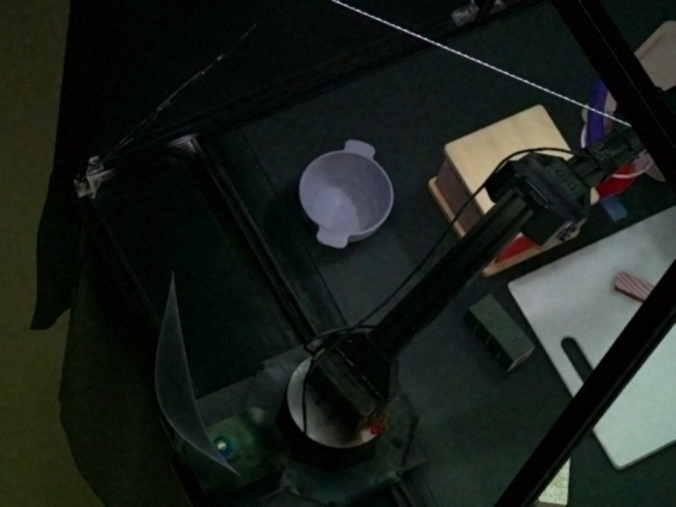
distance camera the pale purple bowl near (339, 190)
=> The camera sees the pale purple bowl near (339, 190) at a depth of 2.75 meters.
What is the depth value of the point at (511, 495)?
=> Measured from the camera, the point at (511, 495) is 1.79 meters away.
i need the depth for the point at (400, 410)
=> Relative to the camera, the point at (400, 410) sits at a depth of 2.61 meters.
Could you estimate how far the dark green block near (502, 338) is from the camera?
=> The estimated depth of the dark green block near (502, 338) from the camera is 2.66 meters.
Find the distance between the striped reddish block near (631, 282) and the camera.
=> Judging by eye, the striped reddish block near (631, 282) is 2.75 meters from the camera.
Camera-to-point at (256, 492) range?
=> From the lens, the point at (256, 492) is about 2.53 meters away.
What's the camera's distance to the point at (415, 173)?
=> Relative to the camera, the point at (415, 173) sits at a depth of 2.78 meters.
